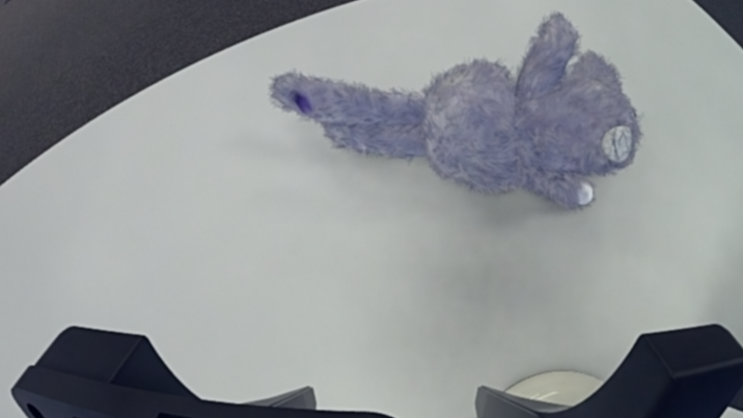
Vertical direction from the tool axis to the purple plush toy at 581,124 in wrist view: up
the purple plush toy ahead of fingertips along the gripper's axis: 215 mm
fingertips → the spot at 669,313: 358 mm
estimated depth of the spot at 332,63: 479 mm
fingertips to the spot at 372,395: 191 mm
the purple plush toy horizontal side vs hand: right
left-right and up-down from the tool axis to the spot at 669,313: right: 293 mm, down: 113 mm
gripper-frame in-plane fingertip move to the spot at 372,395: left: 21 mm, down: 147 mm
